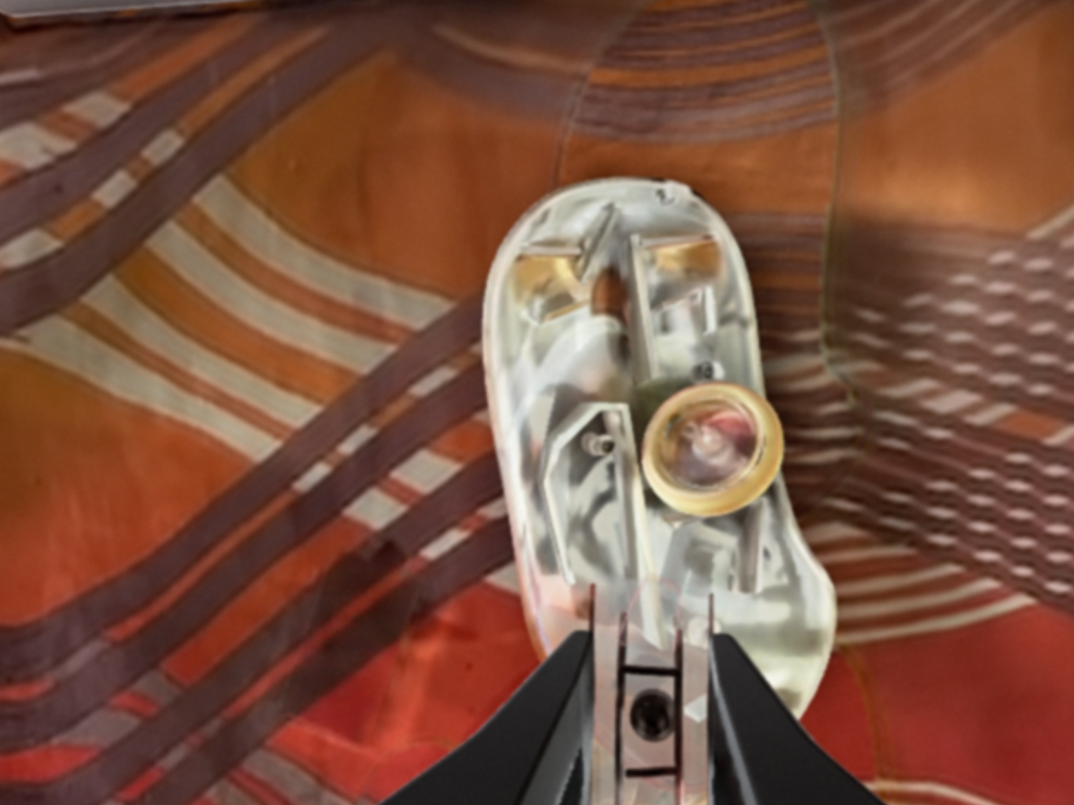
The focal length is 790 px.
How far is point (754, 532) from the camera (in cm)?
14.5
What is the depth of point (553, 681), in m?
0.087
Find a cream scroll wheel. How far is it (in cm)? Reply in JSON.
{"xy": [709, 445], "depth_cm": 13.6}
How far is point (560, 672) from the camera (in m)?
0.090
